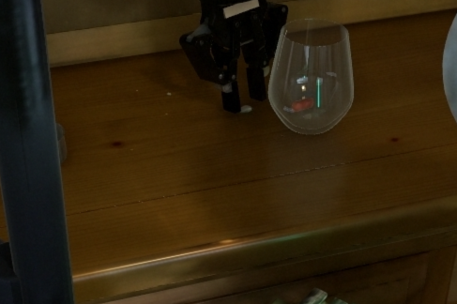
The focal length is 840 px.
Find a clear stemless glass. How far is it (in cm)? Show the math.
Location: (304, 57)
Edge pixels: (311, 17), (311, 133)
Span in the image = 133 - 17 = 116 px
Physical span ≈ 12.3 cm
Depth = focal length * physical span / span in the image = 840 * 12.3 / 116 = 89.1 cm
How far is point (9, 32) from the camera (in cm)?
38.5
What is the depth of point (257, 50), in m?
0.91
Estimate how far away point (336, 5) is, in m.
1.11
